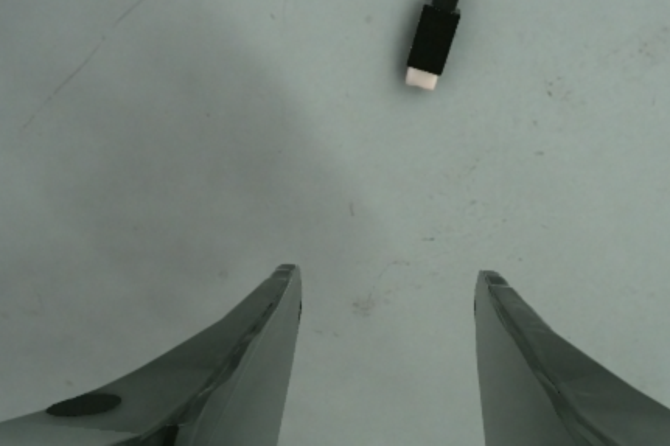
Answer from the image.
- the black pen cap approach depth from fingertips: 9.3 centimetres
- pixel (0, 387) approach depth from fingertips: 4.4 centimetres
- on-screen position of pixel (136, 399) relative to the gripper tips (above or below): below
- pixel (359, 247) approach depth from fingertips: 7.1 centimetres
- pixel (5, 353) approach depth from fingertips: 5.3 centimetres
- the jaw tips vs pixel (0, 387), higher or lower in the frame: higher
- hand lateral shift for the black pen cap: right: 1.5 centimetres
